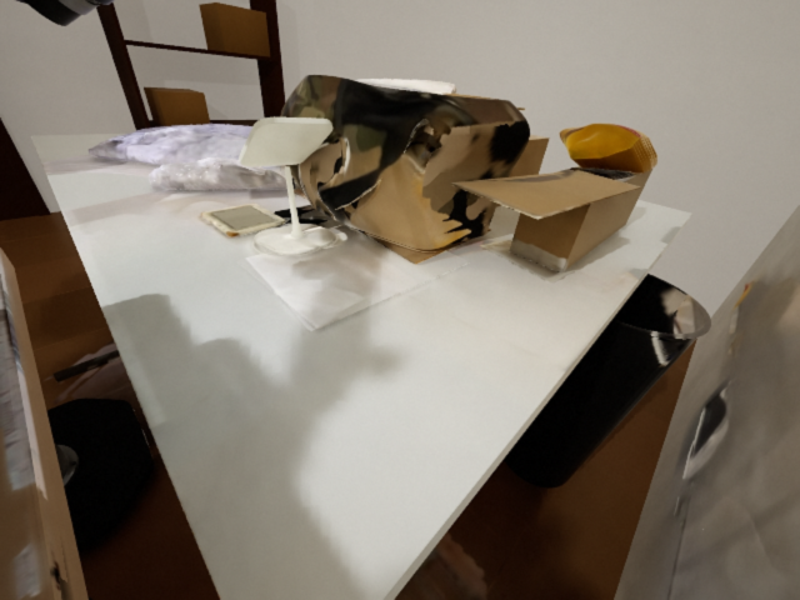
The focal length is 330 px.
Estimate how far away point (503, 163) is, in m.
0.514
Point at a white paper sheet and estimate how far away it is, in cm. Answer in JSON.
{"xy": [354, 284], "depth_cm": 46.0}
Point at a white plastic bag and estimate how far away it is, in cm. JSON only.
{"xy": [189, 174], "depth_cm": 70.3}
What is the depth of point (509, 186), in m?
0.460
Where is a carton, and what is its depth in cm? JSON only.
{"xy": [559, 240], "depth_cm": 53.2}
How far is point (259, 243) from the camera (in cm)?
53.3
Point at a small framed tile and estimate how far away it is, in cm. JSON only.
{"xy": [228, 224], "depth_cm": 57.8}
